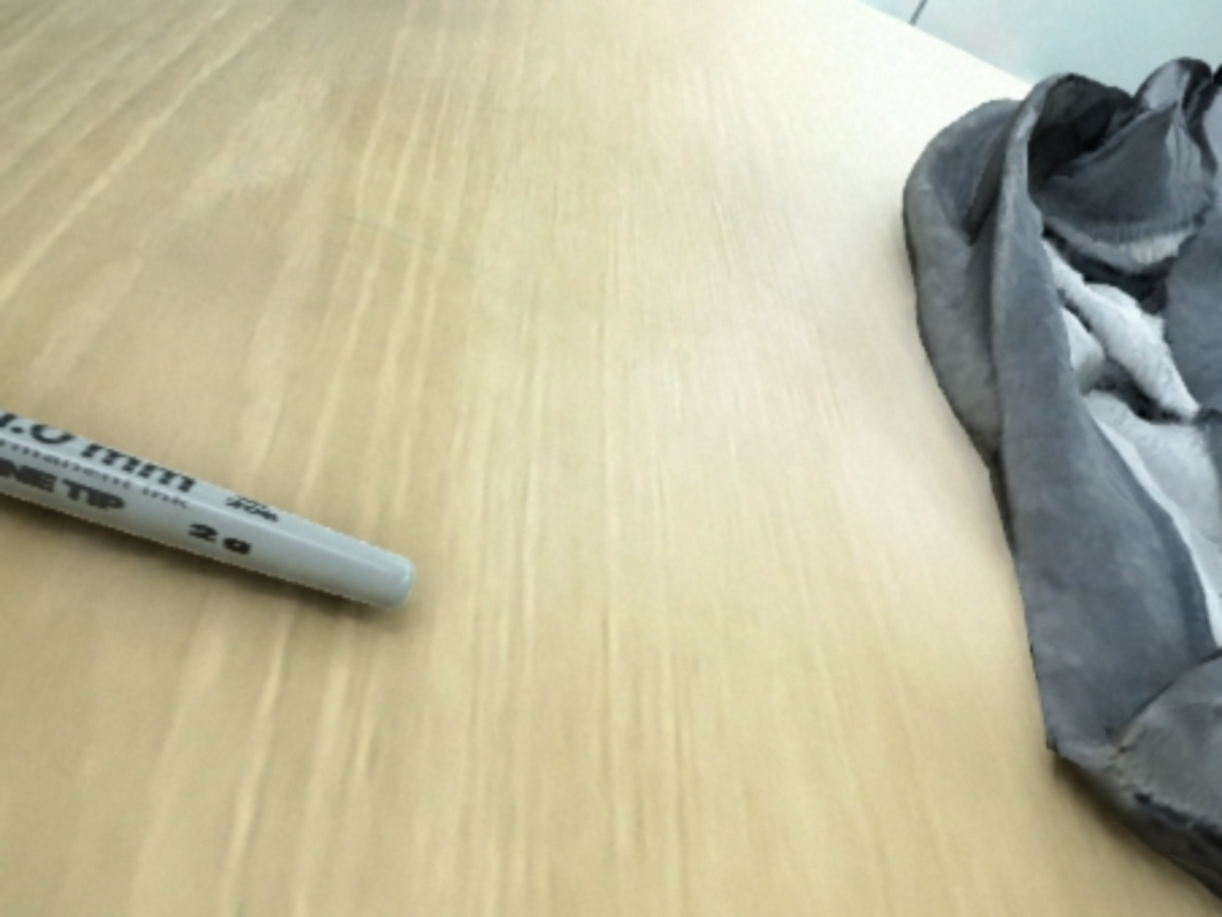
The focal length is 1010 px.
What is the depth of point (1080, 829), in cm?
19.6
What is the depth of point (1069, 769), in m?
0.207
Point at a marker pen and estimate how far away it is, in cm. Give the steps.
Position in the image: (190, 520)
Edges: (118, 530), (141, 460)
Apparent size = √((141 - 118)² + (530 - 460)²) = 74 px
True size ≈ 1.1 cm
Distance = focal length · true size / apparent size = 1010 · 1.1 / 74 = 15.0 cm
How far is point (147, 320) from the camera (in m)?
0.191
